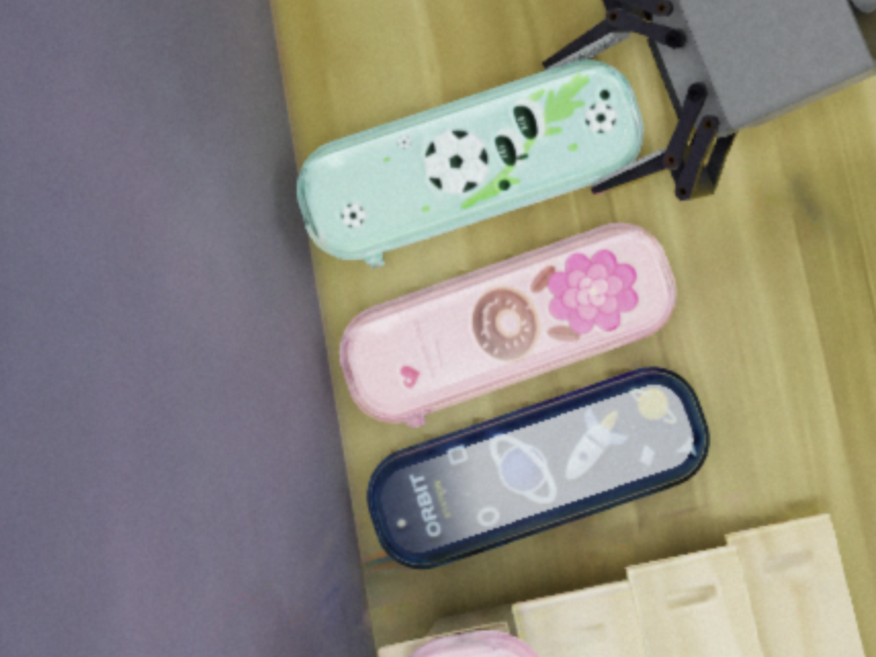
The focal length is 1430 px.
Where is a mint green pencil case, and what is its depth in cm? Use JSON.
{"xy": [445, 164], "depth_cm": 88.6}
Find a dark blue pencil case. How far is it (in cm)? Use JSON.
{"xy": [502, 457], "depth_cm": 89.9}
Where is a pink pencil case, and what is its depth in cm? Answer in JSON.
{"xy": [543, 334], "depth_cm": 90.9}
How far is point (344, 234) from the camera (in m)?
0.886
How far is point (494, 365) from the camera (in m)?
0.908
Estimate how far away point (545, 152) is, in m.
0.883
